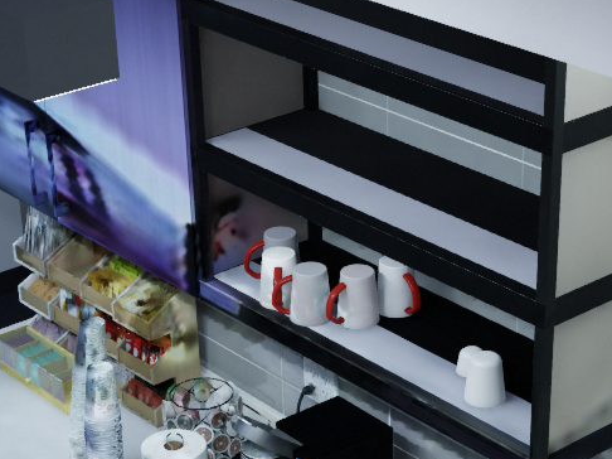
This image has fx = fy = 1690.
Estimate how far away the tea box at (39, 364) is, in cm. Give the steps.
Real size ≈ 14.2 cm
Opposite edges: (25, 385), (55, 343)
Apparent size = √((55 − 25)² + (385 − 343)²) = 52 px
Depth = focal length × real size ÷ apparent size = 1690 × 14.2 ÷ 52 = 461.5 cm
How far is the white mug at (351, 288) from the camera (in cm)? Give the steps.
Real size ≈ 13.2 cm
Opposite edges: (351, 265), (351, 328)
Apparent size = 328 − 265 = 63 px
Depth = focal length × real size ÷ apparent size = 1690 × 13.2 ÷ 63 = 354.1 cm
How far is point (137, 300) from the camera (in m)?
4.384
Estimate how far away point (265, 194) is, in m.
3.429
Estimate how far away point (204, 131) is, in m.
3.562
